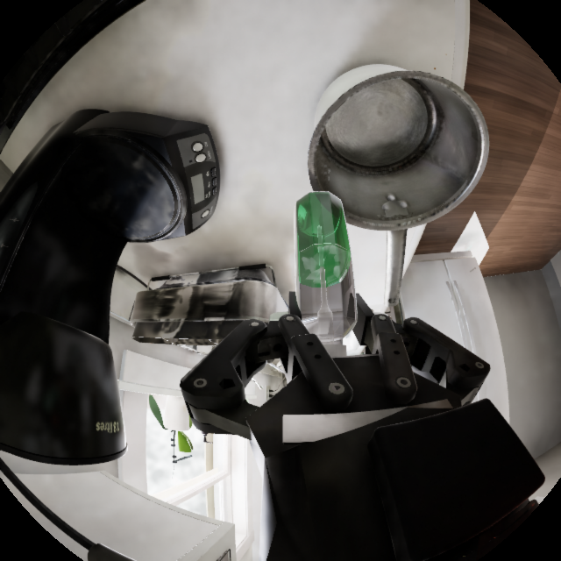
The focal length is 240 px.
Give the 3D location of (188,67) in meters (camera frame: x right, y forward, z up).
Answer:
(-0.080, 0.135, 0.187)

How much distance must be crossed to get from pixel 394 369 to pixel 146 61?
0.283 metres

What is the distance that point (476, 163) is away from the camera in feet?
0.434

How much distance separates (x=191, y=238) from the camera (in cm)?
36.5

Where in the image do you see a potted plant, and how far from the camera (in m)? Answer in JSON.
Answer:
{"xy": [179, 416], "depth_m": 0.587}

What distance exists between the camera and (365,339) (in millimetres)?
136

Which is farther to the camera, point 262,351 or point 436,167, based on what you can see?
point 436,167

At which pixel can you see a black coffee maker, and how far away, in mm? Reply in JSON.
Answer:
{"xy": [72, 221], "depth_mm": 216}

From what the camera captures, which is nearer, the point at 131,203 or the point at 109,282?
the point at 131,203

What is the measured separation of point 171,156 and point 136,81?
93 mm

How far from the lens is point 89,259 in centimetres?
24.0

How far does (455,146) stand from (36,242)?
1.433 feet

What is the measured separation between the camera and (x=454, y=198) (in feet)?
0.558

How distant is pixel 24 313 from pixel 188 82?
0.235 metres

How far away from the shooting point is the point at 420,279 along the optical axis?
177.6 cm

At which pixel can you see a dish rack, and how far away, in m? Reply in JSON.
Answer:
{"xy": [167, 300], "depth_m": 0.396}

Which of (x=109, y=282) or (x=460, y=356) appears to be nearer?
(x=460, y=356)

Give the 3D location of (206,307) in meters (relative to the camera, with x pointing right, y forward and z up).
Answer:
(-0.121, 0.372, -0.044)

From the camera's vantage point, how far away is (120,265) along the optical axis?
1.433ft

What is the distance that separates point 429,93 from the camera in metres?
0.137

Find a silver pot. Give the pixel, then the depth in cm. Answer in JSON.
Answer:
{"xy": [403, 147], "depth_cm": 20.2}
